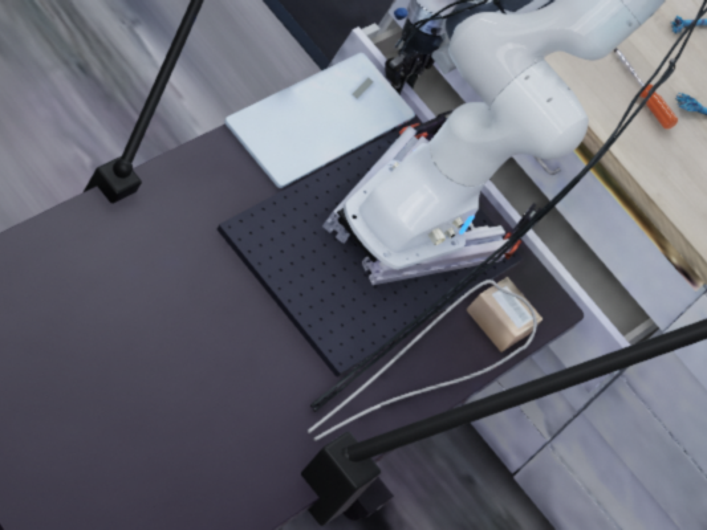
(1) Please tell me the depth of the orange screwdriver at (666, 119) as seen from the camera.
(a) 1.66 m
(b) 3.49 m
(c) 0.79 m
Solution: b
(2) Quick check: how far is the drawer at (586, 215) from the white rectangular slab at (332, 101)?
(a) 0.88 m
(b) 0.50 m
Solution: b
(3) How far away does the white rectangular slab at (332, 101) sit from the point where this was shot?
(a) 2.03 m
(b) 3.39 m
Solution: b
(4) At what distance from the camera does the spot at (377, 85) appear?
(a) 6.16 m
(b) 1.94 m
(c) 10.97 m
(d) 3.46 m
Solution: d
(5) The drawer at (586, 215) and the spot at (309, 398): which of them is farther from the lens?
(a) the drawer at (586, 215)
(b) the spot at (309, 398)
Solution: a
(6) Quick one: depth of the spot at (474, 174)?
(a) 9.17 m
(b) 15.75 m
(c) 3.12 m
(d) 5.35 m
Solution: c
